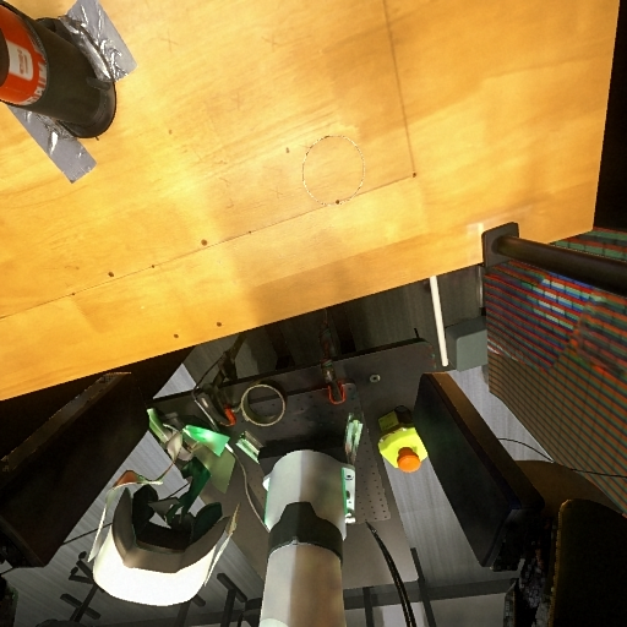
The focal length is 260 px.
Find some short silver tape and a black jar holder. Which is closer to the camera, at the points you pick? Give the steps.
Short silver tape: at (112, 69), depth ≈ 29.2 cm
Black jar holder: at (72, 77), depth ≈ 26.4 cm
Compare the depths: 26.4 < 29.2
Closer to the camera: black jar holder
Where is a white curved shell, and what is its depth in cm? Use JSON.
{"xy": [136, 550], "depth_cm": 38.7}
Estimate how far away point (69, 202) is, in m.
0.354
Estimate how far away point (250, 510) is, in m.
0.681
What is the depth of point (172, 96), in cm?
30.3
